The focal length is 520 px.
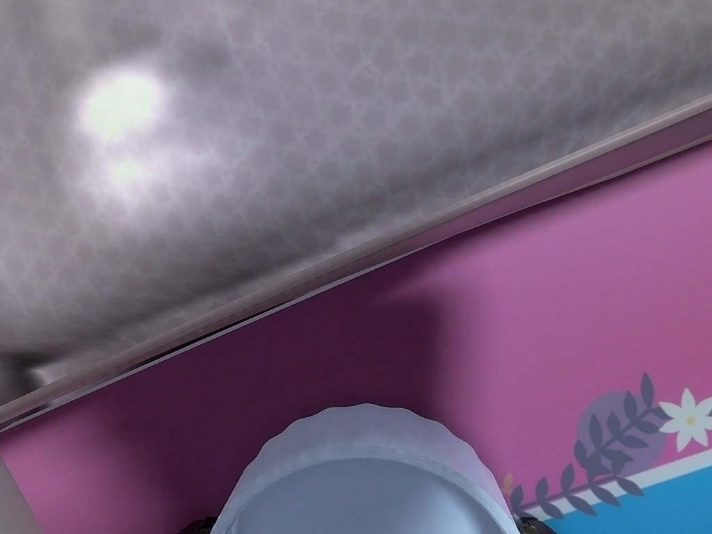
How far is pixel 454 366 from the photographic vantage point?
0.088 meters

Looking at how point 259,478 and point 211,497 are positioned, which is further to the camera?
point 211,497

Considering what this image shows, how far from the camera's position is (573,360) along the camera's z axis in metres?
0.087

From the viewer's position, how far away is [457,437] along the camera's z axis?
90 millimetres

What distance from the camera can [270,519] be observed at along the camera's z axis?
0.092 meters

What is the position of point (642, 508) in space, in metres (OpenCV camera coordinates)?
(0.049, 0.041, 0.089)

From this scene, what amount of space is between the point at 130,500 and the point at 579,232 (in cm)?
9.3

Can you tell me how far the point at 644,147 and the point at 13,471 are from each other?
0.117 meters

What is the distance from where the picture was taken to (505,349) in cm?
8.7

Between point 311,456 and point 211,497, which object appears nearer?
point 311,456

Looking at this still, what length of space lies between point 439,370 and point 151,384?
5.1cm

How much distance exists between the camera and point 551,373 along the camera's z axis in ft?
0.286

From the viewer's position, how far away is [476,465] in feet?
0.267

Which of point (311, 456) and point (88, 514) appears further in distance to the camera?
point (88, 514)

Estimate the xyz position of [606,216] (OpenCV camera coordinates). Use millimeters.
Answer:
(40, -8, 84)

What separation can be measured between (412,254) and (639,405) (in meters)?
0.045

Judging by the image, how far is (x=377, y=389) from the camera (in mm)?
90
